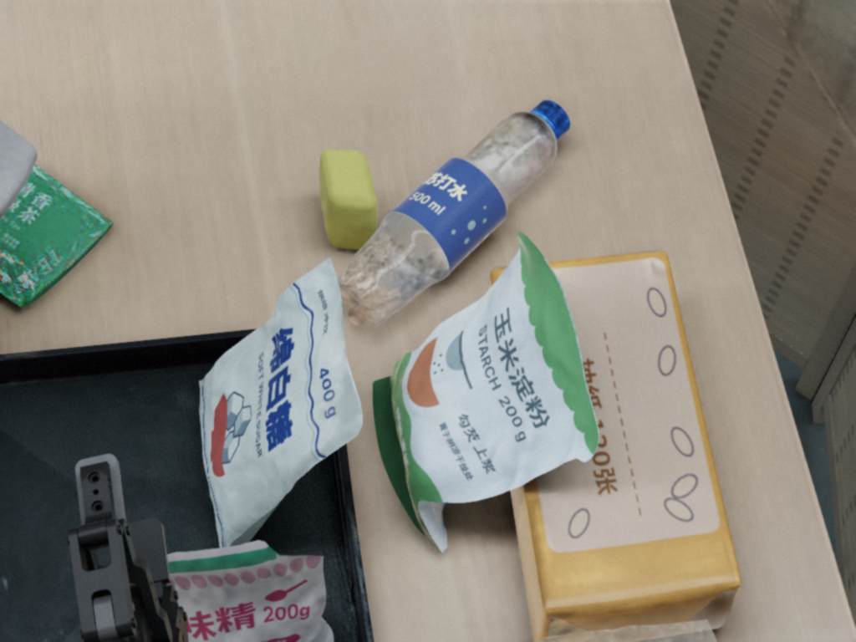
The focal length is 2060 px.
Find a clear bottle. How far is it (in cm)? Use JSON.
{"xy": [498, 172], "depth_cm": 149.1}
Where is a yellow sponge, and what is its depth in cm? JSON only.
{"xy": [337, 190], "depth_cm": 145.7}
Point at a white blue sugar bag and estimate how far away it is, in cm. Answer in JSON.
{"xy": [270, 393], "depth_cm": 132.7}
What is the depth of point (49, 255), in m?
1.495
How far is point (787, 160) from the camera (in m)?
2.036
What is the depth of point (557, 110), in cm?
152.9
